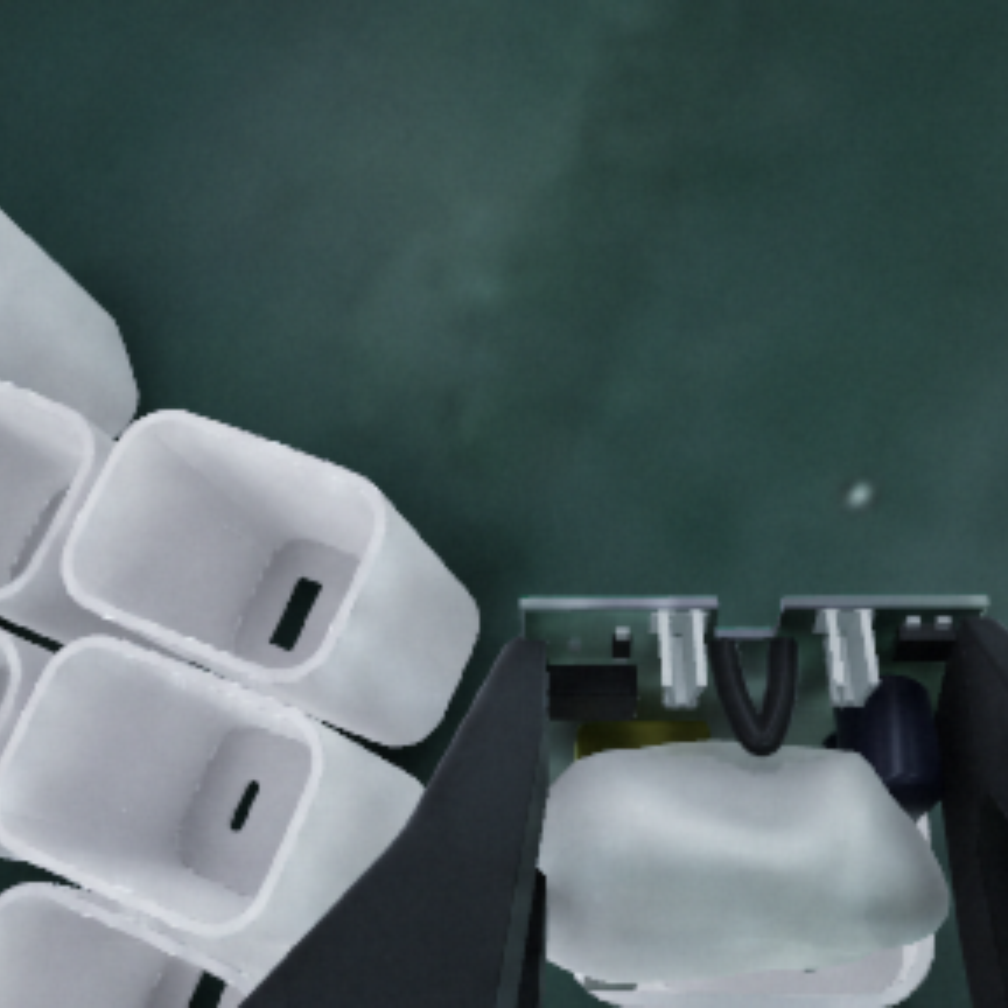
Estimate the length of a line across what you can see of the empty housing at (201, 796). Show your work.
Actual span ≈ 3.0 cm
Edge pixels: (147, 913), (251, 689)
Span in the image = √((251 - 147)² + (913 - 689)²) = 247 px
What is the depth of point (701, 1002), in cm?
17.2
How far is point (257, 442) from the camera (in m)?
0.205
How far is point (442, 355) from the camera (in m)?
0.266
